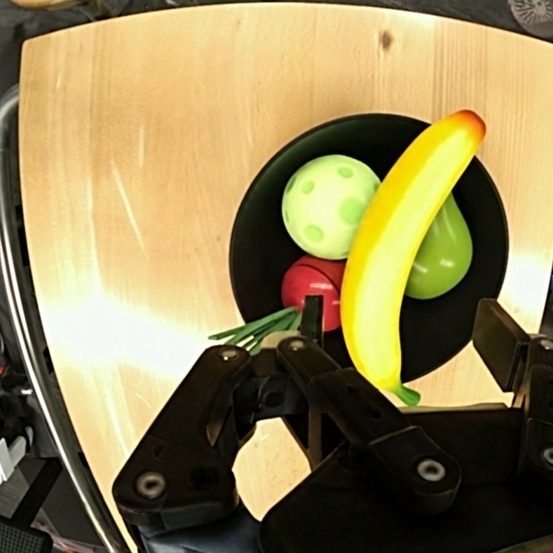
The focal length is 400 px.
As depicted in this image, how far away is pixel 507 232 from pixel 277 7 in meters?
0.217

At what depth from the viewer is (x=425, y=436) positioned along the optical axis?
6.6 centimetres

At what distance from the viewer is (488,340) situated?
5.21 inches

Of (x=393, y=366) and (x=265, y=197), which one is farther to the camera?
(x=265, y=197)

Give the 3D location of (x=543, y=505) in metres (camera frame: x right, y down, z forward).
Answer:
(0.047, 0.043, 0.052)

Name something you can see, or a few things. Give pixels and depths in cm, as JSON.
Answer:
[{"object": "yellow banana", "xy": [442, 148], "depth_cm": 17.1}]

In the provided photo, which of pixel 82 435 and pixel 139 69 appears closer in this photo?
pixel 139 69

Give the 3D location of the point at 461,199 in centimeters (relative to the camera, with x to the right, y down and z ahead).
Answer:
(12.1, -5.2, 23.9)

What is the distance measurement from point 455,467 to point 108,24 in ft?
1.095

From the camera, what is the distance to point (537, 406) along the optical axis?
2.81 inches

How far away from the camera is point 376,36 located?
23.7 centimetres

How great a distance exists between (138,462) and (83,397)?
0.329m

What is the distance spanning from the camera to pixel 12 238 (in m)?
0.330

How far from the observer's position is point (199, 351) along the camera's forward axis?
0.319 metres

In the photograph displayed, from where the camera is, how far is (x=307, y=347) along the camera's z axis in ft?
0.351

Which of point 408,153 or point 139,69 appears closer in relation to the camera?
point 408,153

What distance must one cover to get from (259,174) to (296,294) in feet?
0.243

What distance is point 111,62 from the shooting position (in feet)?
0.829
